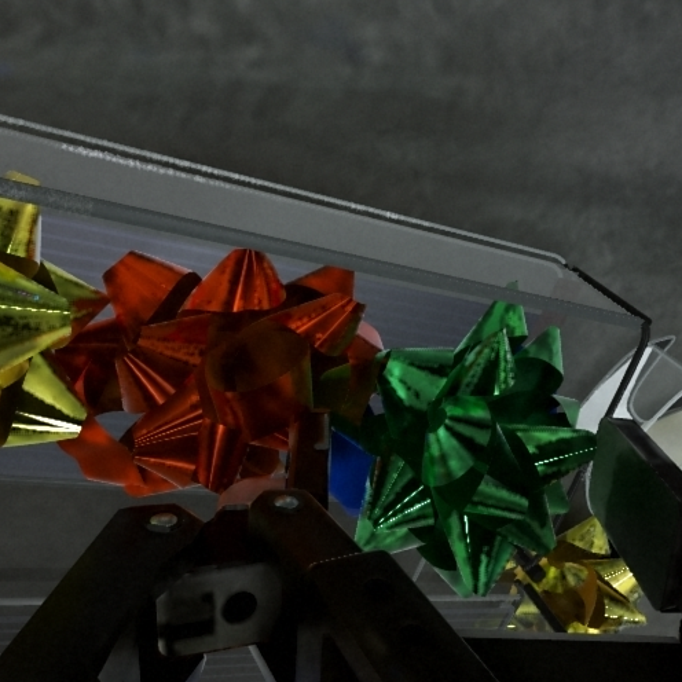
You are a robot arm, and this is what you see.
Query: What's the spatial distance between pixel (150, 398) and the green bow located at (442, 491)? Roughly is fine. Answer in a sentence.
Result: The distance is about 7 cm.
Query: What is the depth value of the green bow located at (442, 491)? Roughly is fine. Tell me briefly.
Result: Roughly 18 cm from the viewpoint.
Query: Which is the far one, pixel (281, 553) or pixel (226, 387)? Answer in a sentence.
Result: Pixel (226, 387) is farther.
